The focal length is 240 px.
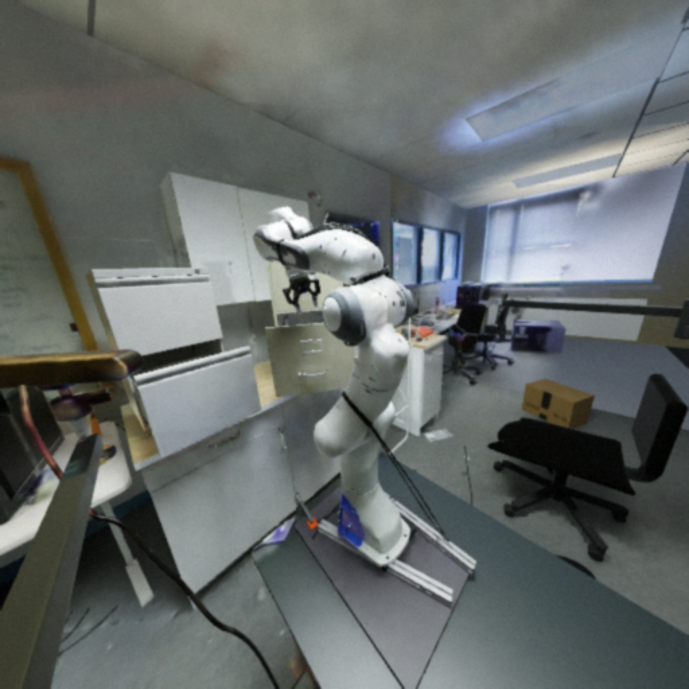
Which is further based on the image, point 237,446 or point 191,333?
point 237,446

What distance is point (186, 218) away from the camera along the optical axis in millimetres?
1423

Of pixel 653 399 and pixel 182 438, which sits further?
pixel 653 399

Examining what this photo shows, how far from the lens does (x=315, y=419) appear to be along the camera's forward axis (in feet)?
4.983

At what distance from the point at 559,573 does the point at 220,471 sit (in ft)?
4.096

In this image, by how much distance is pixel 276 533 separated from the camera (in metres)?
0.751

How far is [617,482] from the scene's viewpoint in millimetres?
1177

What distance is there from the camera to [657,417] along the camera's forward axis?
3.569 feet

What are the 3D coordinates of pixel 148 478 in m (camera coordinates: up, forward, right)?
(-0.518, 0.928, -0.757)

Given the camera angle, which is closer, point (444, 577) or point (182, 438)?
point (444, 577)

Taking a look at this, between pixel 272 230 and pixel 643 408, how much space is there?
6.482ft

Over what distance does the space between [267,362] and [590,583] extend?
179.3cm

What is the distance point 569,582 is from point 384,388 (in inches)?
27.83

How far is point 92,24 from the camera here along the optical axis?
3.950 ft

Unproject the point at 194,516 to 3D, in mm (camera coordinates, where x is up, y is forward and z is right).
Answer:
(-769, 1076, -673)

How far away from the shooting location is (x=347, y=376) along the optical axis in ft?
3.422

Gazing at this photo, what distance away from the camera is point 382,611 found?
565 mm
